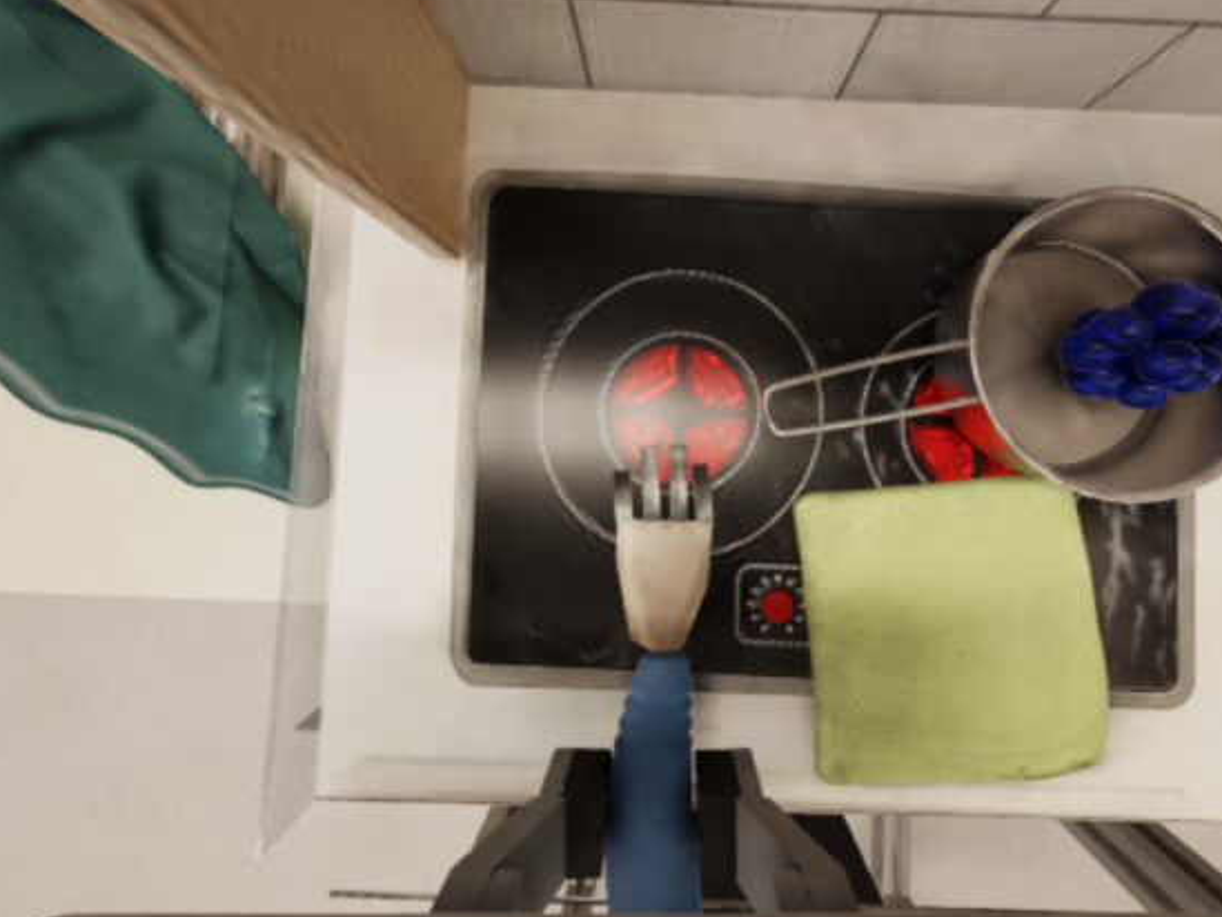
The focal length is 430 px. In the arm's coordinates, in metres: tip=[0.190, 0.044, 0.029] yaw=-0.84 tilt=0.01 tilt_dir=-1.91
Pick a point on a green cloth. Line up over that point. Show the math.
Green cloth: pixel (900, 633)
Where the gripper would land: (657, 671)
Gap right in the image: about 0.088 m
Gap up in the image: about 0.016 m
Image right, in the arm's axes = (cos(yaw), sin(yaw)) = (cos(-0.84), sin(-0.84)) = (0.667, -0.745)
Image up, in the arm's axes = (-sin(yaw), cos(yaw)) = (0.745, 0.667)
Move = gap right * image right + gap up * image up = 0.088 * (0.667, -0.745) + 0.016 * (0.745, 0.667) = (0.071, -0.055) m
New position = tip + move = (0.190, 0.044) + (0.071, -0.055) = (0.261, -0.011) m
Length of the move = sqrt(0.071^2 + (-0.055)^2) = 0.090 m
Lined up before the move (within 0.02 m)? 0.090 >= 0.02, so no
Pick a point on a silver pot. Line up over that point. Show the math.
Silver pot: pixel (1154, 461)
Where the gripper would land: (657, 671)
Gap right in the image: about 0.173 m
Gap up in the image: about 0.079 m
Image right, in the arm's axes = (cos(yaw), sin(yaw)) = (cos(-0.84), sin(-0.84)) = (0.667, -0.745)
Image up, in the arm's axes = (-sin(yaw), cos(yaw)) = (0.745, 0.667)
Move = gap right * image right + gap up * image up = 0.173 * (0.667, -0.745) + 0.079 * (0.745, 0.667) = (0.174, -0.076) m
New position = tip + move = (0.190, 0.044) + (0.174, -0.076) = (0.364, -0.032) m
Length of the move = sqrt(0.174^2 + (-0.076)^2) = 0.190 m
Lined up before the move (within 0.02 m)? 0.190 >= 0.02, so no
